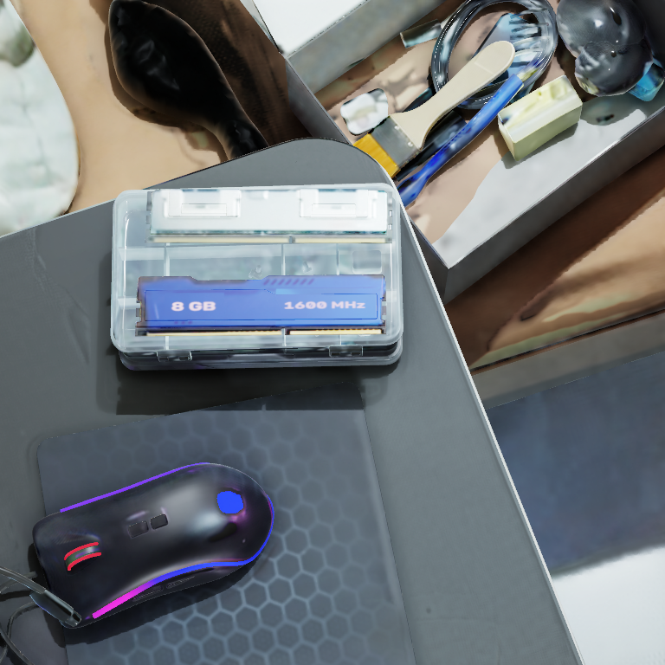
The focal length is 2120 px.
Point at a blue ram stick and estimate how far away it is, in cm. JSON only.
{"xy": [281, 308], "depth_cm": 112.7}
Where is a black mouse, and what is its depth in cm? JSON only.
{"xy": [185, 538], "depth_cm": 110.9}
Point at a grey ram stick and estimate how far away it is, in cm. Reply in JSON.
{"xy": [233, 224], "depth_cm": 114.6}
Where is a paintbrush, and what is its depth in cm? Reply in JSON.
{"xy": [399, 128], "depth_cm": 155.7}
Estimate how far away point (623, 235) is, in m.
1.565
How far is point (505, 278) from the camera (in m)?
1.556
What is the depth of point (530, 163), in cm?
156.9
